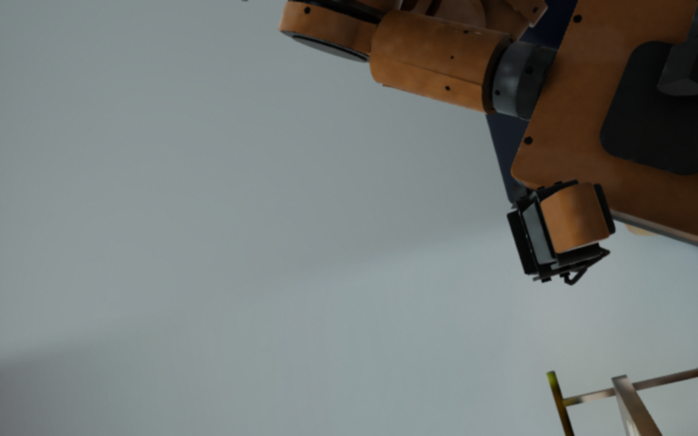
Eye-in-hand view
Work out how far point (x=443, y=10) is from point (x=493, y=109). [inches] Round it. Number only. 6
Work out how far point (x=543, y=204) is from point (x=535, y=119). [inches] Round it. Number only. 5
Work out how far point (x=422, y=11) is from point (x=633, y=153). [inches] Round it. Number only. 9
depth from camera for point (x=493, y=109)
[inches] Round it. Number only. 20
